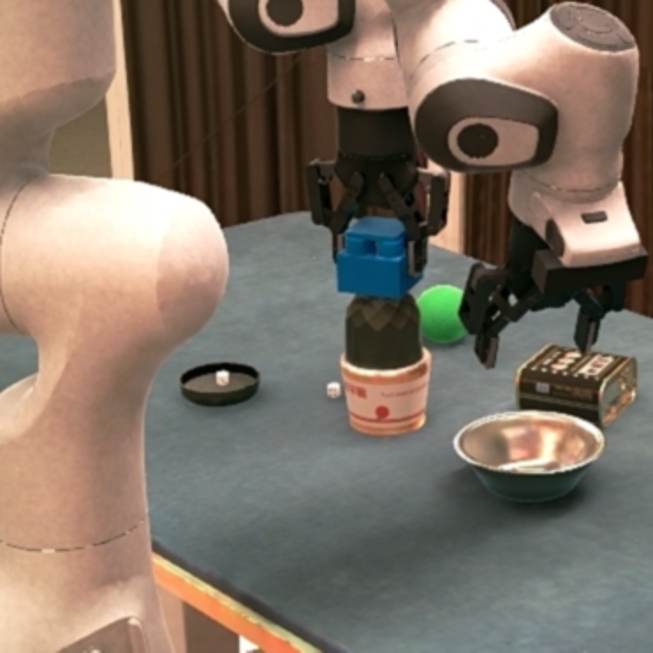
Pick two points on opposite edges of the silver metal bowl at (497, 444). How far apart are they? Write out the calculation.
Actual size ~ 12.1 cm
Edge pixels: (461, 456), (598, 456)
Size in pixels = 598 - 461 = 137 px
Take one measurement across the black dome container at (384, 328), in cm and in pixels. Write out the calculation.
Actual size ~ 7.4 cm
Edge pixels: (344, 332), (422, 330)
Size in pixels = sqrt((422 - 344)**2 + (332 - 330)**2) = 78 px
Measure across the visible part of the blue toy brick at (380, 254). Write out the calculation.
Actual size ~ 7.7 cm
Edge pixels: (377, 295), (384, 218)
Size in pixels = sqrt((384 - 377)**2 + (295 - 218)**2) = 77 px
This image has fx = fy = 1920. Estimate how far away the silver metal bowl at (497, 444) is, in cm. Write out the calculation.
Depth = focal length * actual size / size in pixels = 1920 * 12.1 / 137 = 169.6 cm
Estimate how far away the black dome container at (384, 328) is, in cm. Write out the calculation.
Depth = focal length * actual size / size in pixels = 1920 * 7.4 / 78 = 182.2 cm
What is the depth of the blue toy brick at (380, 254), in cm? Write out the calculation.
Depth = focal length * actual size / size in pixels = 1920 * 7.7 / 77 = 192.0 cm
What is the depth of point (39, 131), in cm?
124.3
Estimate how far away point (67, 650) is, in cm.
130.7
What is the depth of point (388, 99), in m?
1.73
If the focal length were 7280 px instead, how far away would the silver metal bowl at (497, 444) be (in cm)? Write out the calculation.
Depth = focal length * actual size / size in pixels = 7280 * 12.1 / 137 = 643.0 cm
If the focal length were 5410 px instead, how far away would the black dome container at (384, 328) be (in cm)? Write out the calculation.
Depth = focal length * actual size / size in pixels = 5410 * 7.4 / 78 = 513.3 cm
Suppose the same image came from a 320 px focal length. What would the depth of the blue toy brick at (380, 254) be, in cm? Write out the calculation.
Depth = focal length * actual size / size in pixels = 320 * 7.7 / 77 = 32.0 cm
